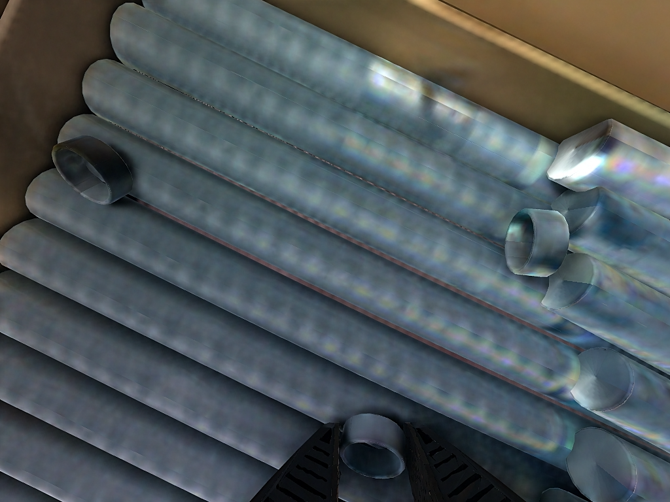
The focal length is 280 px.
Please report the distance between the lens and the metal ring at pixel [388, 463].

Roughly 8.0 centimetres.

Depth estimate for the surface at [313, 145], please.

Roughly 8.6 centimetres.

Distance of the surface at [121, 159] from the lens?

Roughly 7.8 centimetres.

depth from camera for the surface at [208, 30]

Roughly 8.6 centimetres.

